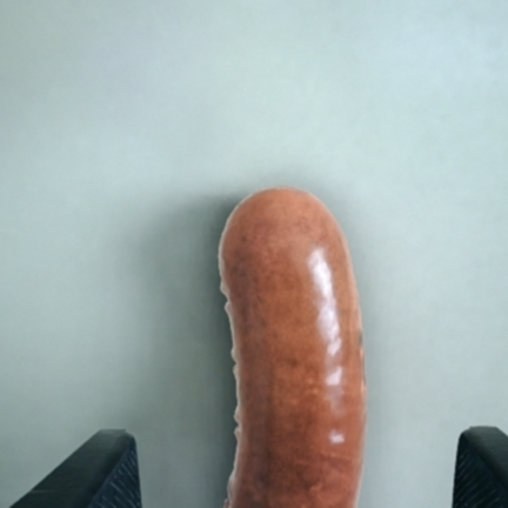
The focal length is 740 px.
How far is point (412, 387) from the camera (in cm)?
17.3
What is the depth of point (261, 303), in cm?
14.6
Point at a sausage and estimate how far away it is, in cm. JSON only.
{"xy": [320, 327], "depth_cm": 14.5}
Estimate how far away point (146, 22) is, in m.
0.164
